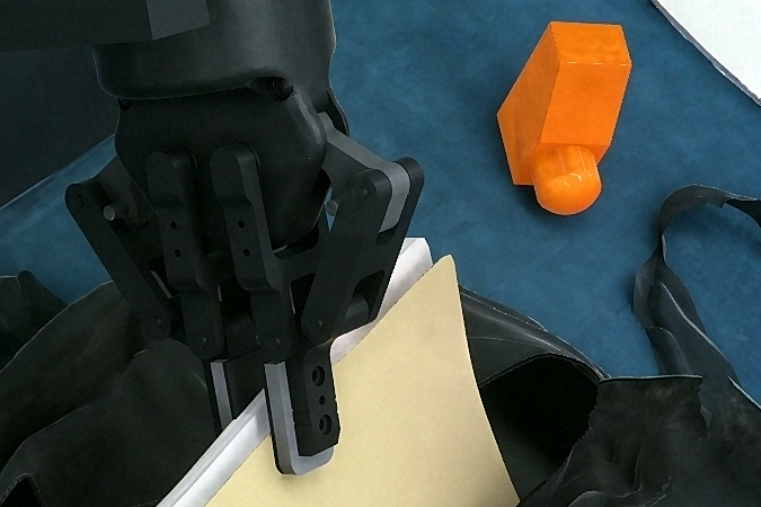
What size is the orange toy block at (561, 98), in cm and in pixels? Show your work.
Actual size ~ 7.3 cm
Endpoints: (537, 199), (580, 23)
Size in pixels = sqrt((580 - 537)**2 + (199 - 23)**2) = 181 px
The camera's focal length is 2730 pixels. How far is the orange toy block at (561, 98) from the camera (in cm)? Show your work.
Depth = focal length * actual size / size in pixels = 2730 * 7.3 / 181 = 110.1 cm
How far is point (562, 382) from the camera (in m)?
1.068
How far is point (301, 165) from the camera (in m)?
0.823
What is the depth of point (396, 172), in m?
0.813
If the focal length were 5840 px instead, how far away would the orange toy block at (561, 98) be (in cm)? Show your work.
Depth = focal length * actual size / size in pixels = 5840 * 7.3 / 181 = 235.5 cm
